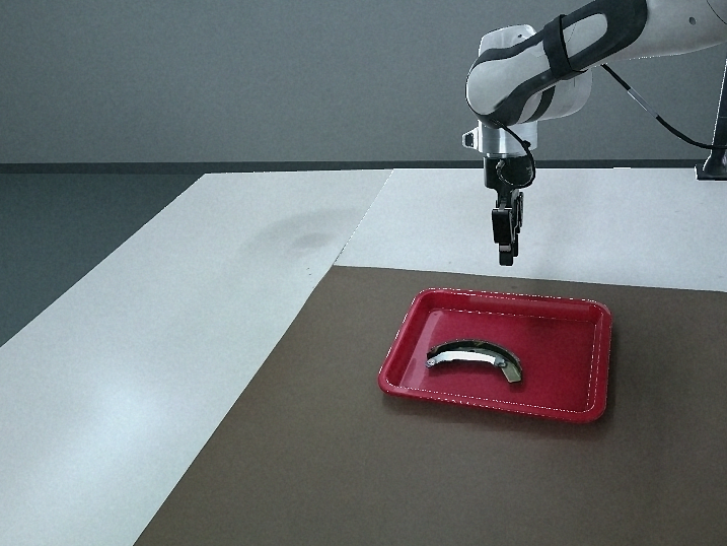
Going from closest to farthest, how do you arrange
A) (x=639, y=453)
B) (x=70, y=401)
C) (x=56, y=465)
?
(x=639, y=453)
(x=56, y=465)
(x=70, y=401)

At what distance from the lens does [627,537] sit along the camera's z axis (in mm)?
692

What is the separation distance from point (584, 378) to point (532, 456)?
0.165 m

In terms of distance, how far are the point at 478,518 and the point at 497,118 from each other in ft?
1.658

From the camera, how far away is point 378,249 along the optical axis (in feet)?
4.300

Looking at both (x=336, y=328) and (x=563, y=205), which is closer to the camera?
(x=336, y=328)

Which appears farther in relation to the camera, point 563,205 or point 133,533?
point 563,205

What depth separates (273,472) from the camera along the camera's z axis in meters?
0.860

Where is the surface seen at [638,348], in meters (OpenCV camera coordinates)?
(0.430, 0.118, 0.932)

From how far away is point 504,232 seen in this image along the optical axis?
91.6 centimetres

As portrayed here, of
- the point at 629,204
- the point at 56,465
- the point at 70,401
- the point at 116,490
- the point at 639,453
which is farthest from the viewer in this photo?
the point at 629,204

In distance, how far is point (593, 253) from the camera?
1.160 meters

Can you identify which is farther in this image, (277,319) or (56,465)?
(277,319)

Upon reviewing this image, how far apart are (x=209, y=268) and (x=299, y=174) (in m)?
0.477

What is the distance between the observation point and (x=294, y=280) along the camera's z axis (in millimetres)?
1266

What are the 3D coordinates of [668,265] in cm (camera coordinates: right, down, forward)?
(55.9, -1.4, 108.9)

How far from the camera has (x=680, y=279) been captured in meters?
1.051

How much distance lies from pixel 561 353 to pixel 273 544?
0.514m

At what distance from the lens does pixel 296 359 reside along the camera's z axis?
3.451 ft

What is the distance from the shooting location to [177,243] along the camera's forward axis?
149.9 cm

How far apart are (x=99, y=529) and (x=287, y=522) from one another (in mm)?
268

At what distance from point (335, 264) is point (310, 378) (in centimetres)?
34.4

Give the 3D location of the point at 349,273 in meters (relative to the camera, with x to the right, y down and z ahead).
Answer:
(-0.029, 0.001, 1.248)
